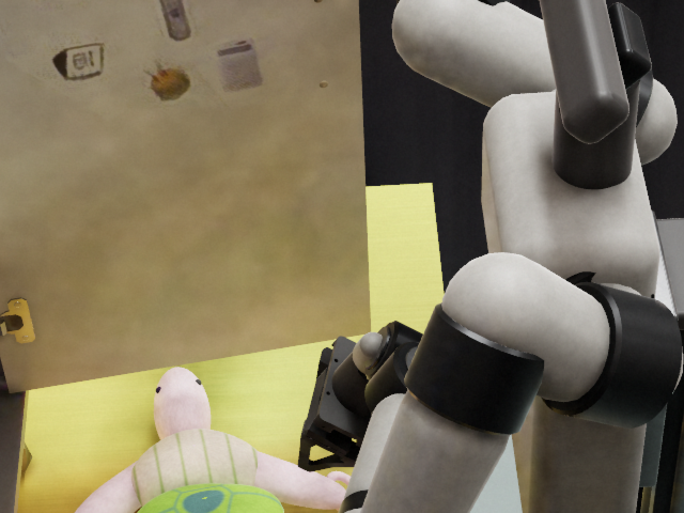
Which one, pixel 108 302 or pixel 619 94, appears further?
pixel 108 302

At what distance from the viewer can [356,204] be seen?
5.947 feet

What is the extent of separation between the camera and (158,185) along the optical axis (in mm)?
1747

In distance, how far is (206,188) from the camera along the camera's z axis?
176.2 centimetres

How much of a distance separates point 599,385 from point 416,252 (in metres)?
0.885

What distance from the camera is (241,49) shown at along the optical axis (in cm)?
165.2

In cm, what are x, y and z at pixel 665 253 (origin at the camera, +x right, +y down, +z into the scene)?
(25.9, -0.2, 155.4)

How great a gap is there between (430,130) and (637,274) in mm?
1417

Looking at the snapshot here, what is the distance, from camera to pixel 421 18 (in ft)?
4.994

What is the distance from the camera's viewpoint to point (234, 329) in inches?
75.05

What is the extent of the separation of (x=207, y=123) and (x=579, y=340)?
20.04 inches

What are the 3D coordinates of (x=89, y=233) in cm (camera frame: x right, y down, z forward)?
(-23.2, -2.1, 177.4)

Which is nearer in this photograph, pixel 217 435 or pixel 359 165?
pixel 359 165

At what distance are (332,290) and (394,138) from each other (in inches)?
36.94

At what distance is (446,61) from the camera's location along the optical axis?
1.530 m

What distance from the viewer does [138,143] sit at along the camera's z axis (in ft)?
5.599

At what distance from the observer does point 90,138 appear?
169.2cm

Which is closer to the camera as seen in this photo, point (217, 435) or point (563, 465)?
point (563, 465)

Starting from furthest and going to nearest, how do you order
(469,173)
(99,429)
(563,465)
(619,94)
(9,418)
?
(469,173), (99,429), (9,418), (563,465), (619,94)

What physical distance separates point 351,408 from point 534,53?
411mm

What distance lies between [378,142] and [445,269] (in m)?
0.295

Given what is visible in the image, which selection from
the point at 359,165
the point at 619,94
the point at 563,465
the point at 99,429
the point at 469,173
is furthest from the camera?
the point at 469,173

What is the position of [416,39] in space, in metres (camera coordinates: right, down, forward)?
(0.059, -0.172, 1.527)
